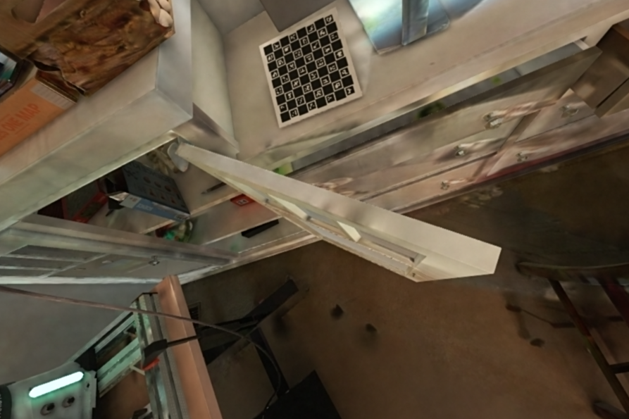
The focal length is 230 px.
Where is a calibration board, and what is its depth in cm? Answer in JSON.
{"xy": [311, 58], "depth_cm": 46.2}
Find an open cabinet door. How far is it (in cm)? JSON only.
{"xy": [410, 245], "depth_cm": 24.7}
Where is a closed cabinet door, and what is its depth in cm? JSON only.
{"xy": [86, 258], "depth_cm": 81.1}
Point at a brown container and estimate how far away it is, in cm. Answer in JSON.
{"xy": [54, 18], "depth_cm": 28.5}
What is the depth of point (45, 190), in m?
0.431
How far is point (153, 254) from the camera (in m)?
0.893
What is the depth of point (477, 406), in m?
0.862
